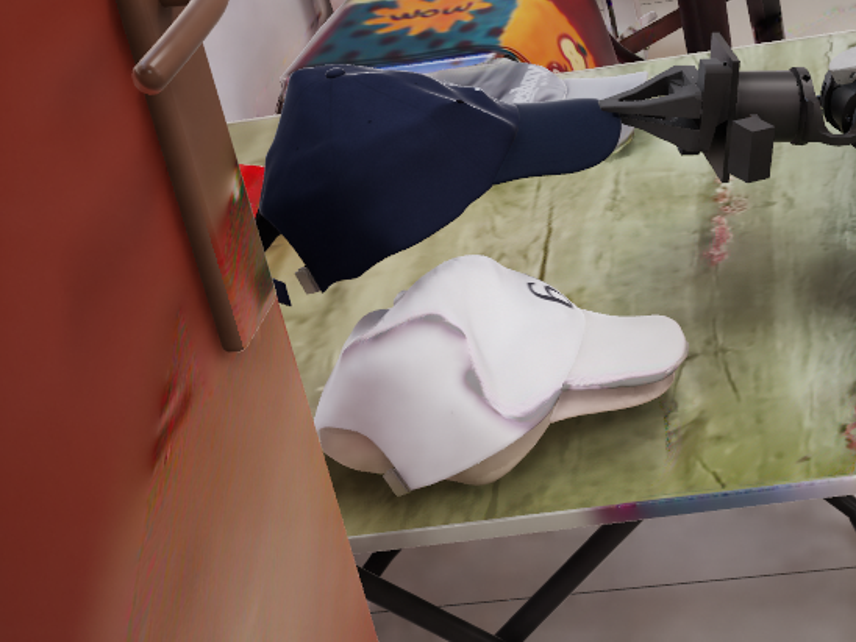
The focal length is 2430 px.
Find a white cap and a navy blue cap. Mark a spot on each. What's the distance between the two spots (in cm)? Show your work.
White cap: pixel (497, 336), depth ≈ 179.3 cm
Navy blue cap: pixel (355, 158), depth ≈ 178.8 cm
Difference across the image ≈ 16.8 cm
Depth difference = 179.3 − 178.8 = 0.5 cm
Distance = √(difference across the image² + depth difference²) = √(16.8² + 0.5²) = 16.8 cm
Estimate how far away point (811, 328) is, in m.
1.927
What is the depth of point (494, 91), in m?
2.395
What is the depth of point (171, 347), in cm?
131.1
